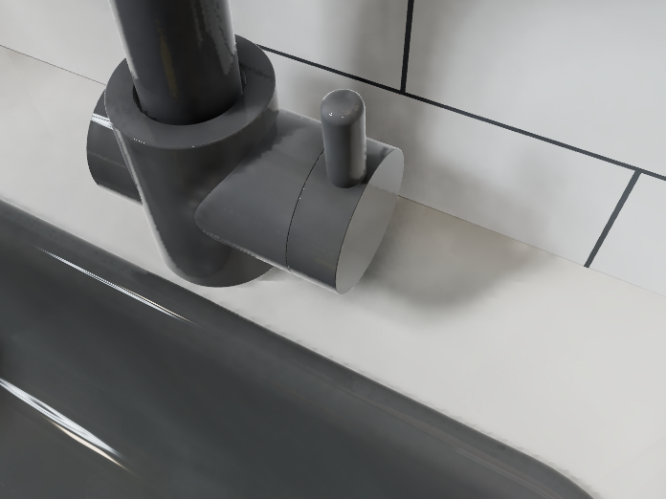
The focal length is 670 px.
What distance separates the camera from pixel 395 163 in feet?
0.445

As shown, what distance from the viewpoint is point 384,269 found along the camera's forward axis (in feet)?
0.528

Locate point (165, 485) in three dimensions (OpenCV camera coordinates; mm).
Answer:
(-49, 69, 190)

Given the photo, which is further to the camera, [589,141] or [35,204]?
[35,204]

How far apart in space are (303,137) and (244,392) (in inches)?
2.39

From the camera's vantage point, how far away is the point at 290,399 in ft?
0.469

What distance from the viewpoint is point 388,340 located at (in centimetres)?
15.0

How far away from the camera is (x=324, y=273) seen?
0.128 metres

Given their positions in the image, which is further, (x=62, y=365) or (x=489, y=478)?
(x=62, y=365)

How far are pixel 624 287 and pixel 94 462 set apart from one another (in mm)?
154

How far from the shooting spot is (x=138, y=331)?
0.520 feet

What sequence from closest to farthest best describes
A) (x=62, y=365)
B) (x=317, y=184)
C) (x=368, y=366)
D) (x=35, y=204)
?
1. (x=317, y=184)
2. (x=368, y=366)
3. (x=35, y=204)
4. (x=62, y=365)

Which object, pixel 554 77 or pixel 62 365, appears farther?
pixel 62 365

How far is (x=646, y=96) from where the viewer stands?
120 mm

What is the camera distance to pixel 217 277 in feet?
0.508

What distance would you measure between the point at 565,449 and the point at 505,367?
0.020 metres

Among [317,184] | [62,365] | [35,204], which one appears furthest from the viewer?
[62,365]

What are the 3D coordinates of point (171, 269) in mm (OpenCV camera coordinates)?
(-39, 5, 160)

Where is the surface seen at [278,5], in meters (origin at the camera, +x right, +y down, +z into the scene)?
(-0.012, -0.053, 0.144)

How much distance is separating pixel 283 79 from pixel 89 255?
64 mm

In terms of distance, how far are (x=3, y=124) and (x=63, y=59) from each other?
28mm

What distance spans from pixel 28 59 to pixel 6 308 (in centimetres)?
8.2

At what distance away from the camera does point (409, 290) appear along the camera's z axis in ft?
0.517
